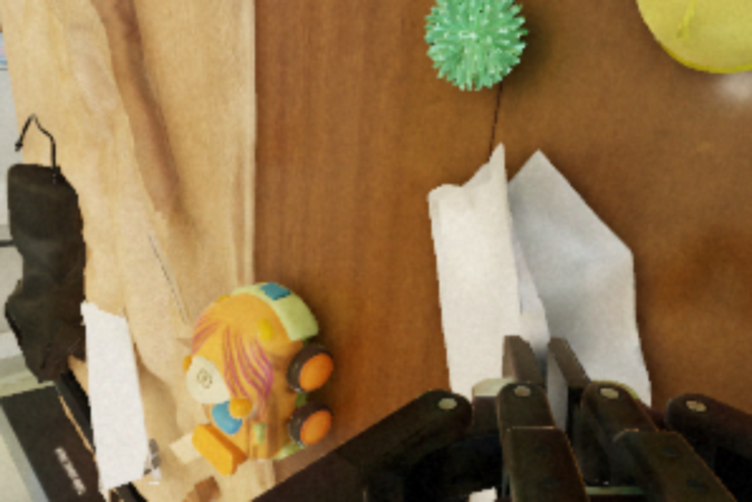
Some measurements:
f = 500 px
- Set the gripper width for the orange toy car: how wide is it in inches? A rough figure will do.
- 4 in.
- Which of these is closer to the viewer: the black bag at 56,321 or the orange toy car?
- The orange toy car.
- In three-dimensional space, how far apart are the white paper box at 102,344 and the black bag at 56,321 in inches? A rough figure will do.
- 6 in.
